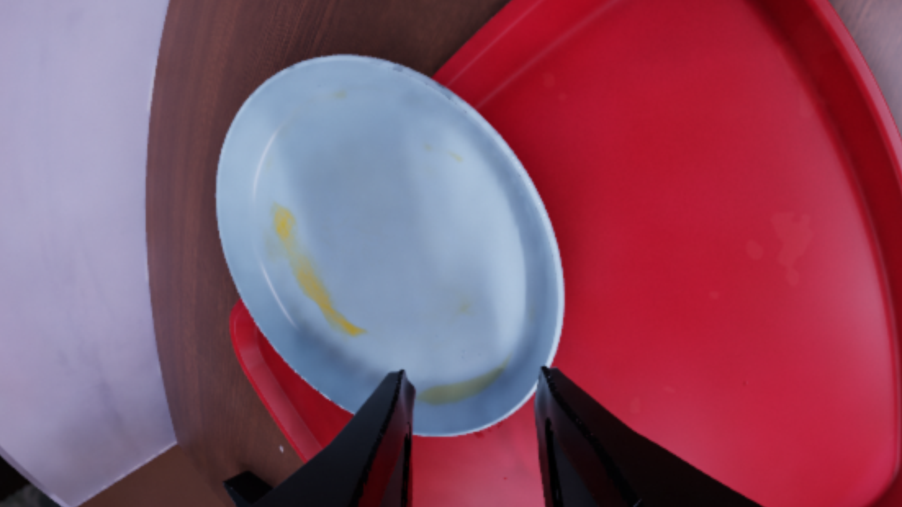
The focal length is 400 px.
<question>Estimate the distance between the fingertips and the spot at pixel (698, 71). Report lengths in cm. A rough figure will do.</question>
<answer>12 centimeters</answer>
<question>What distance lies between the spot at pixel (401, 17) and the tips of the gripper, in cm? A rough figure will do.</question>
<answer>16 centimeters</answer>
